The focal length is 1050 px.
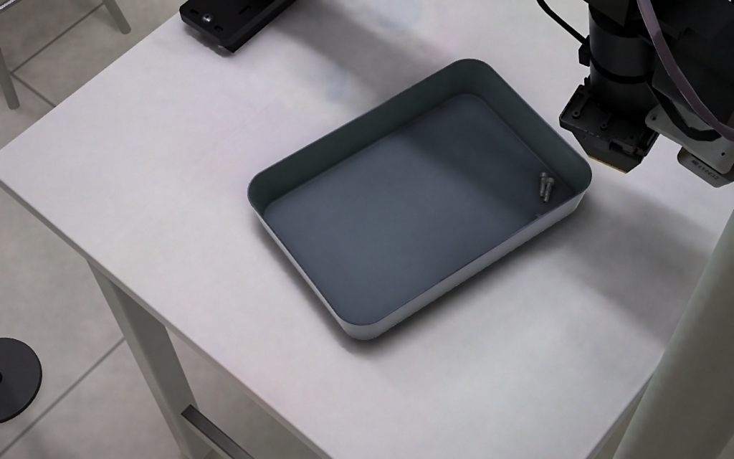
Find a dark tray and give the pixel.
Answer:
(469,183)

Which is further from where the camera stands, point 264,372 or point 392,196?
point 392,196

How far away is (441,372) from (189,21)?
447 mm

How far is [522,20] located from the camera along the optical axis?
1.070 metres

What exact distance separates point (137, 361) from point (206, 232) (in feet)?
1.488

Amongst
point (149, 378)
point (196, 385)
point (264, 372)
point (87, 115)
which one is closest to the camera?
point (264, 372)

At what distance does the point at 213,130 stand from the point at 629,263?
0.407m

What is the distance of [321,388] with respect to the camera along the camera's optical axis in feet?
2.811

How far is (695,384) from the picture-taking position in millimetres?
215

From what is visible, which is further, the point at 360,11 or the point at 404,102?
the point at 360,11

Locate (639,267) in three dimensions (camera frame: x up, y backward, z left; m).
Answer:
(-0.033, -0.910, -0.237)

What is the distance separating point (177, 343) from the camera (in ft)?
5.620

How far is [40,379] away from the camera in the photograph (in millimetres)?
1676

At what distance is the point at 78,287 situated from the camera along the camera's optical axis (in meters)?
1.775

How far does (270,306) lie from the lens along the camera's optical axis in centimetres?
89.9

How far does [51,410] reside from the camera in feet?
5.431

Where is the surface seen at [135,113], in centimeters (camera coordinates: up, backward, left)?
(11.3, -101.8, 22.5)

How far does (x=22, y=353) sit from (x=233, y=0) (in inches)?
34.61
